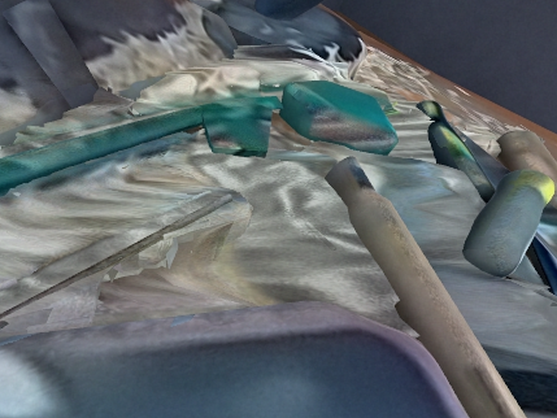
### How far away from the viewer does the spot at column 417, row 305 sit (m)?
0.108 meters.

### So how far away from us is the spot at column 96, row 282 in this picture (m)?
0.081 meters.

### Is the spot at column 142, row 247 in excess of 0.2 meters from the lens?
No.

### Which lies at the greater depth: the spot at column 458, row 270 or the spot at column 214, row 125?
The spot at column 214, row 125.

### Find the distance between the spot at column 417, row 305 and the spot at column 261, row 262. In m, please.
0.054 meters.

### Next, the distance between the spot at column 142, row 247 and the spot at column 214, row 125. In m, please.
0.094 meters.

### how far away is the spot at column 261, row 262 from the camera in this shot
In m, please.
0.117 meters.

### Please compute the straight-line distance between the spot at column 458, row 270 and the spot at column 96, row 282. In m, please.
0.144 meters.

